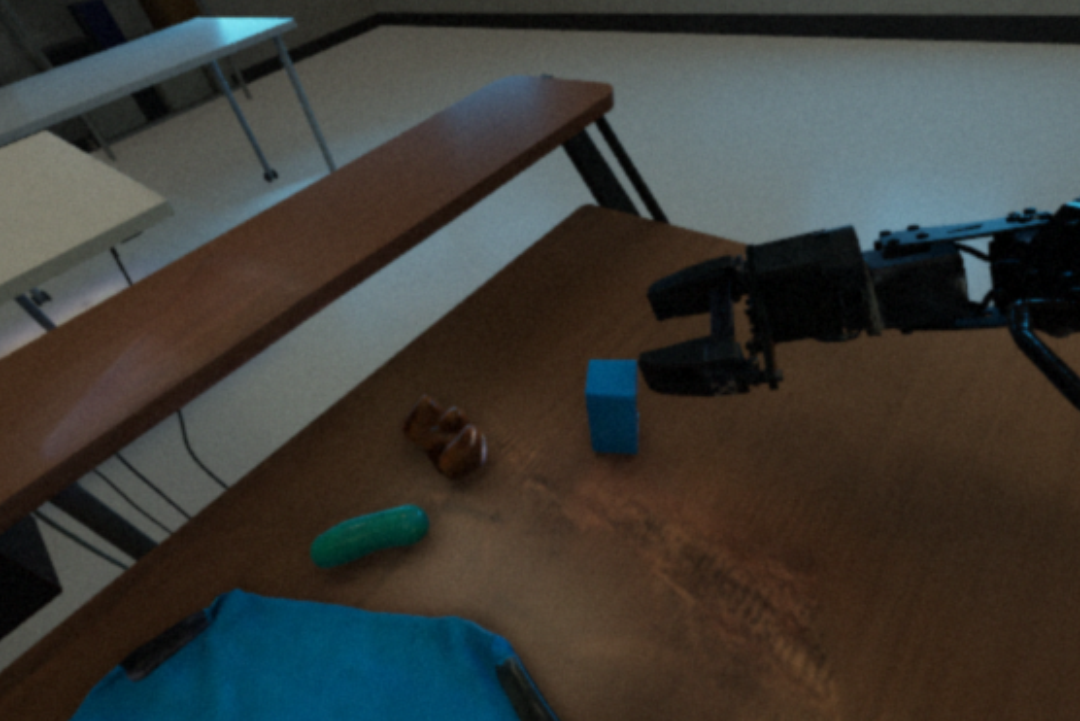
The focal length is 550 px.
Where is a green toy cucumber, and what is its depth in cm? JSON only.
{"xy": [405, 527], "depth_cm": 33.2}
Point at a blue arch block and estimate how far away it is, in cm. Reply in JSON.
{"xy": [608, 416], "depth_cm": 34.1}
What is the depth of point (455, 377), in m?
0.450
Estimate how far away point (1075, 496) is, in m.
0.293
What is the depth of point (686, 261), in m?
0.502
